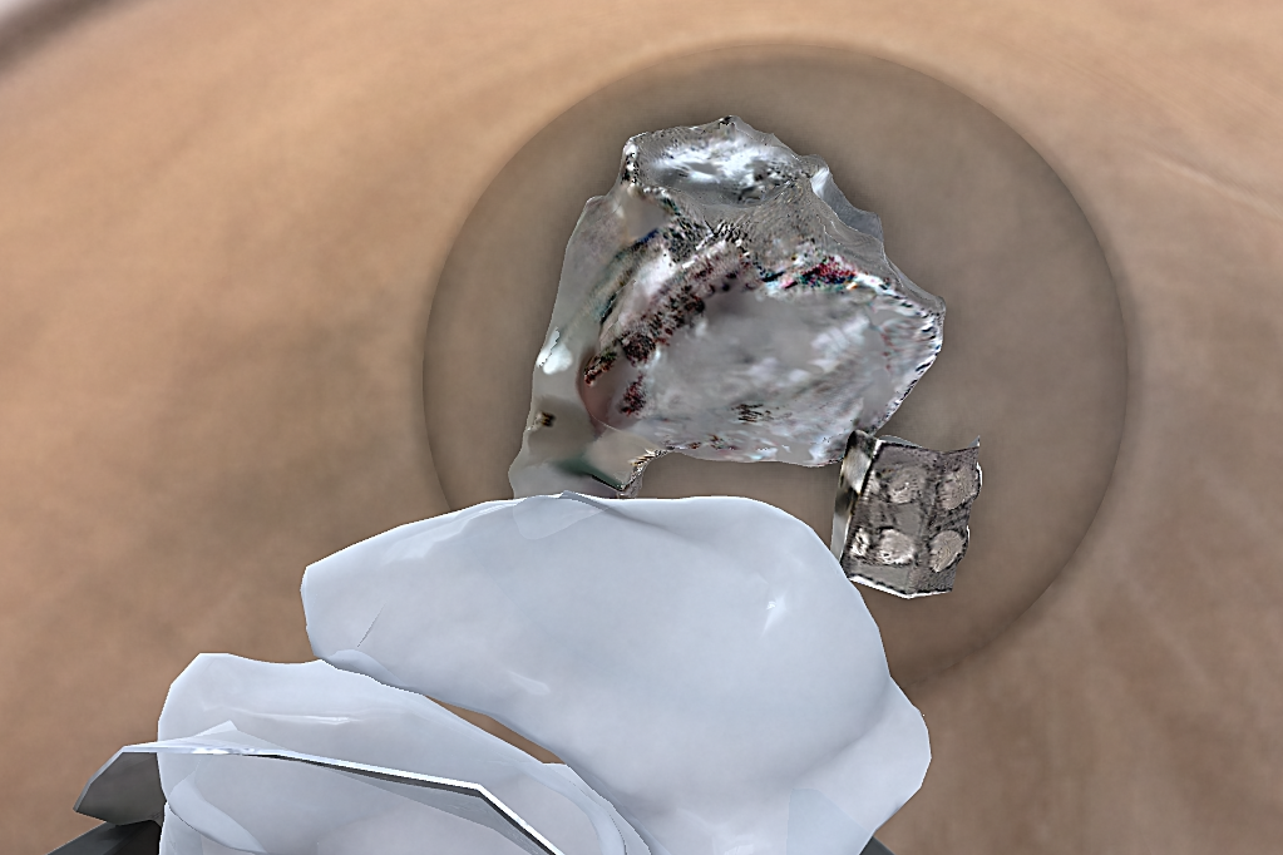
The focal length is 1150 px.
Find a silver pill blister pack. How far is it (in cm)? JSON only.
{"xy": [923, 533], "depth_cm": 29.9}
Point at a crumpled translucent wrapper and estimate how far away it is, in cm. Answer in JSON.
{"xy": [665, 638], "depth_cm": 9.1}
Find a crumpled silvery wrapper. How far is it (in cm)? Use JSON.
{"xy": [689, 342], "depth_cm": 28.8}
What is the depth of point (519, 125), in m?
0.298
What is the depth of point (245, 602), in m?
0.248
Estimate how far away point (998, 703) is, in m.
0.320
